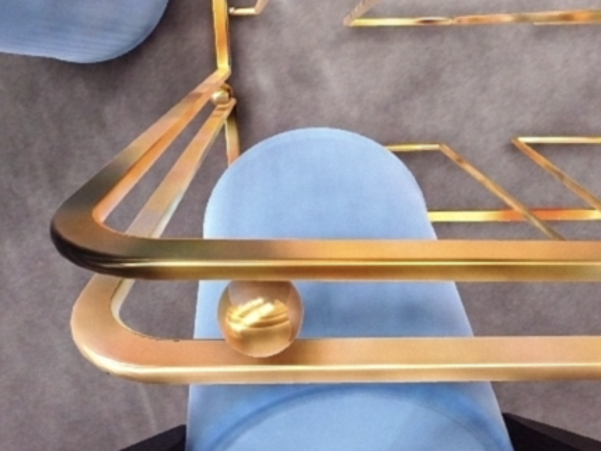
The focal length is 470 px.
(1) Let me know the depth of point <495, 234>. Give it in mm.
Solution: 241
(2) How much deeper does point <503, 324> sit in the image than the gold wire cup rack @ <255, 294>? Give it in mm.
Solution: 215
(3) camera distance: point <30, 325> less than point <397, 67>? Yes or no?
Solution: no
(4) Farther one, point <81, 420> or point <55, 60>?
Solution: point <81, 420>
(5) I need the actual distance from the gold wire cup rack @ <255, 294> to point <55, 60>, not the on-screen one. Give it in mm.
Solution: 199
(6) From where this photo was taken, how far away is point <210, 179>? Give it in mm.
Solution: 224
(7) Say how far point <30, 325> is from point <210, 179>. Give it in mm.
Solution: 131
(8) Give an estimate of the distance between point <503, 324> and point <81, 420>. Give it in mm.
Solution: 251
